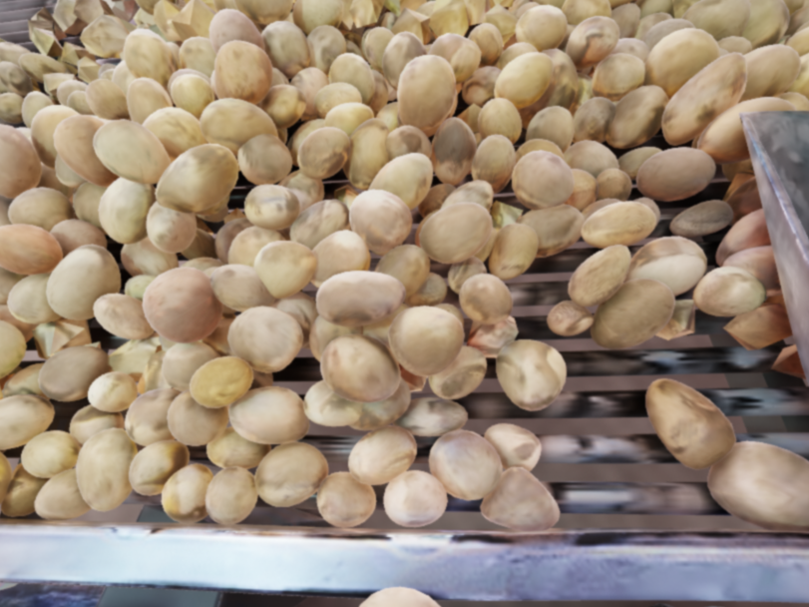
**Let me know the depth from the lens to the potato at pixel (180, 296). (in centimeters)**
approx. 22.0cm

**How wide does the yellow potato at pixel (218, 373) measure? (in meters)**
approx. 0.039m

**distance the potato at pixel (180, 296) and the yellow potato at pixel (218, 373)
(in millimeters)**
approx. 51mm

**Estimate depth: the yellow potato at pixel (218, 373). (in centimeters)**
approx. 22.1cm

